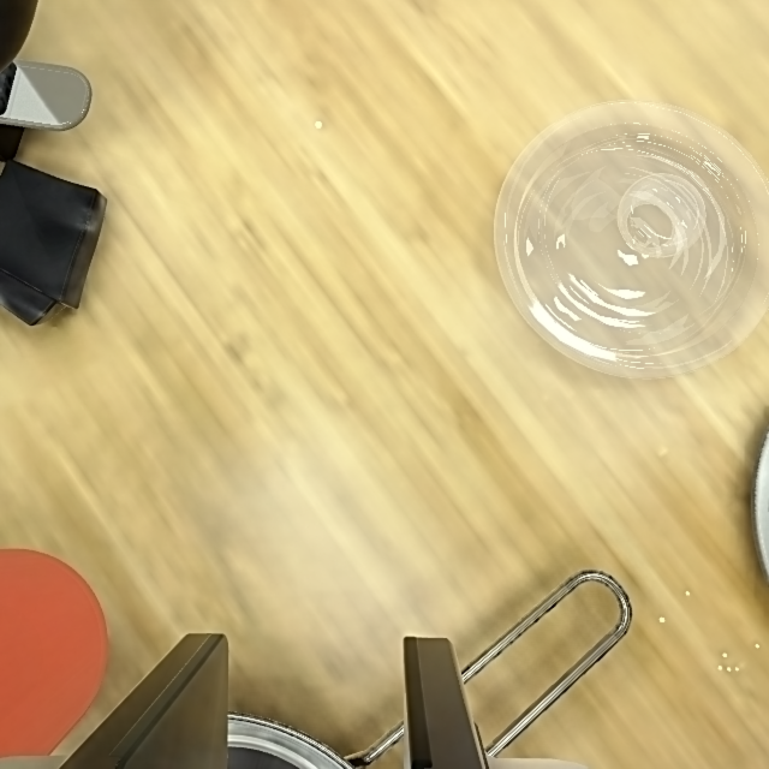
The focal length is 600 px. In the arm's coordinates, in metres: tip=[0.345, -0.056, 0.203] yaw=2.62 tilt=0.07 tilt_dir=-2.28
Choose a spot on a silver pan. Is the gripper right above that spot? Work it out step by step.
Silver pan: pixel (506, 641)
Spot straight below the gripper: (348, 578)
Offset right in the picture: about 0.045 m
Offset up in the picture: about -0.014 m
Picture right, in the arm's axes = (cos(yaw), sin(yaw)) = (cos(2.62), sin(2.62)) = (-0.867, 0.498)
Picture up, in the arm's axes = (-sin(yaw), cos(yaw)) = (-0.498, -0.867)
Move = offset right * picture right + offset up * picture up = 0.045 * (-0.867, 0.498) + (-0.014) * (-0.498, -0.867) = (-0.032, 0.035) m
Target = tip + move = (0.345, -0.056) + (-0.032, 0.035) = (0.313, -0.021) m
Distance to move = sqrt((-0.032)^2 + 0.035^2) = 0.047 m
Lined up (within 0.02 m)? 0.047 >= 0.02, so no
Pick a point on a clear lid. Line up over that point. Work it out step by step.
Clear lid: pixel (637, 184)
Spot straight below the gripper: (348, 578)
Offset right in the picture: about 0.085 m
Offset up in the picture: about 0.115 m
Picture right, in the arm's axes = (cos(yaw), sin(yaw)) = (cos(2.62), sin(2.62)) = (-0.867, 0.498)
Picture up, in the arm's axes = (-sin(yaw), cos(yaw)) = (-0.498, -0.867)
Move = offset right * picture right + offset up * picture up = 0.085 * (-0.867, 0.498) + 0.115 * (-0.498, -0.867) = (-0.131, -0.057) m
Target = tip + move = (0.345, -0.056) + (-0.131, -0.057) = (0.214, -0.113) m
Distance to move = sqrt((-0.131)^2 + (-0.057)^2) = 0.143 m
Lined up to begin with (within 0.02 m)? 0.143 >= 0.02, so no
